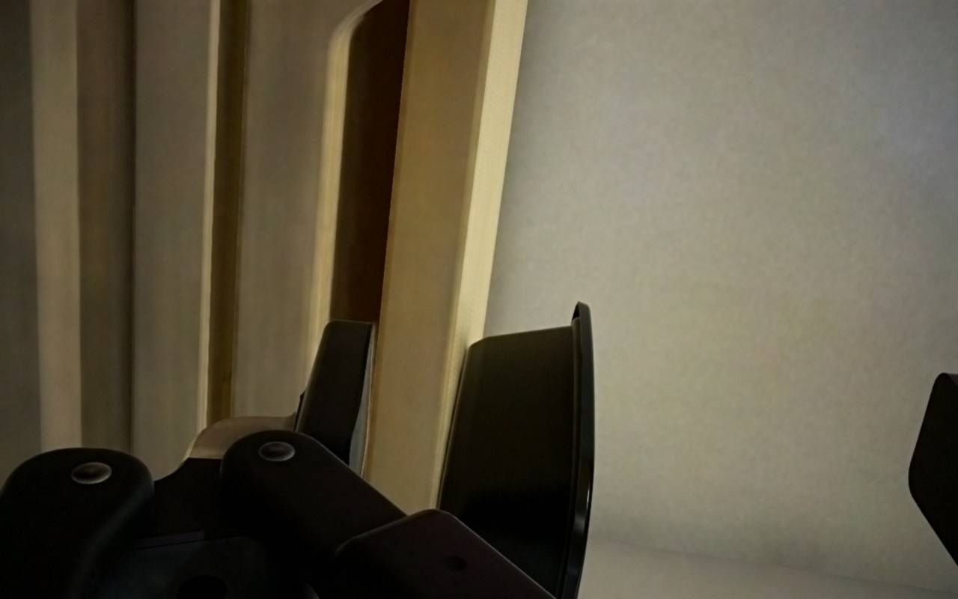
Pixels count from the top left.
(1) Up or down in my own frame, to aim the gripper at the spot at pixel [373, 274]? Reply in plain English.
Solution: In gripper coordinates, the vertical direction toward the spot at pixel [373, 274] is down.
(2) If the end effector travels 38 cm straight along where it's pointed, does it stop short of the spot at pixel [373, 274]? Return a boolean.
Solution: False
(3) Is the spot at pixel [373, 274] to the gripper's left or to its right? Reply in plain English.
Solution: To reach the spot at pixel [373, 274], the hand has to go left.
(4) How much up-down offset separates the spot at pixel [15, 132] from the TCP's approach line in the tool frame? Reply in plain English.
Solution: In the tool frame, the up-or-down offset from the tool line to the spot at pixel [15, 132] is 1.6 cm up.
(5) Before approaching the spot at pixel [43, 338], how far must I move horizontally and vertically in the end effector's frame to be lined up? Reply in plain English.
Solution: To center the spot at pixel [43, 338] on the tool axis, the gripper moves 14.1 cm left and 3.8 cm down.
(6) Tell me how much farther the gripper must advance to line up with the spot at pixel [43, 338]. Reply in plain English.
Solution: Moving straight along its axis, the tool tip reaches the level of the spot at pixel [43, 338] after 9.0 cm.
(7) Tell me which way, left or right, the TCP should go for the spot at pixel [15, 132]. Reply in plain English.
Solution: To reach the spot at pixel [15, 132], the hand has to go left.
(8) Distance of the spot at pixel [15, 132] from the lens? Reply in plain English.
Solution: The depth of the spot at pixel [15, 132] is 25.2 cm.
